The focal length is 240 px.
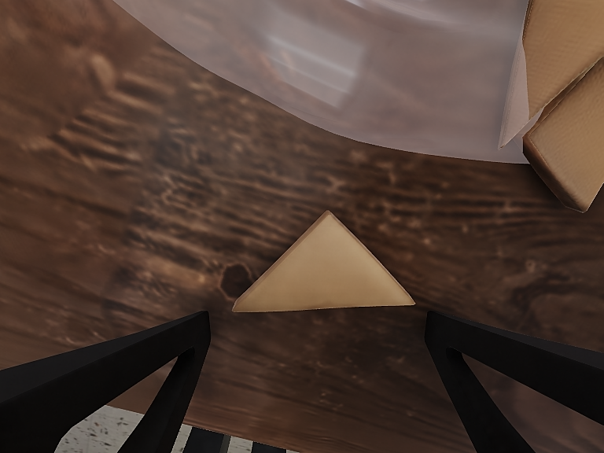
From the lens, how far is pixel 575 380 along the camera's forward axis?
4.7cm

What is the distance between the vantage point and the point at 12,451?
35 millimetres

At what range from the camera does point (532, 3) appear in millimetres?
62

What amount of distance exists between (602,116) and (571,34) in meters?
0.025

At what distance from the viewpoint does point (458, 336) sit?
80 mm

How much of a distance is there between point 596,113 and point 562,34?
2.4 cm

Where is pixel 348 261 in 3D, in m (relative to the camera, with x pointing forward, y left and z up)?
(0.083, -0.016, -0.012)

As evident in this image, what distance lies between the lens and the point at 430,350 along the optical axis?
9.7cm

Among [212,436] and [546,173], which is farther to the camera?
[212,436]

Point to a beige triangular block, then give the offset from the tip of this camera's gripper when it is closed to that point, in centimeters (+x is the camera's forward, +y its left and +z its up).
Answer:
(325, 263), offset (-1.9, -0.1, 2.8)

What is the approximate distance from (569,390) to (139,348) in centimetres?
9.3

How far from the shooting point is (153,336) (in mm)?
64

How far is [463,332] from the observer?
78mm

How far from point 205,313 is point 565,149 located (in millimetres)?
130

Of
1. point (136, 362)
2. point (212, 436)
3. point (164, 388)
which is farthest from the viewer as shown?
point (212, 436)

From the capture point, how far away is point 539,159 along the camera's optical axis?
72 millimetres

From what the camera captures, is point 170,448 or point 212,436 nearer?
point 170,448

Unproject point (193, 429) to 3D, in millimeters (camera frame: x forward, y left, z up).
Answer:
(366, 164, -304)
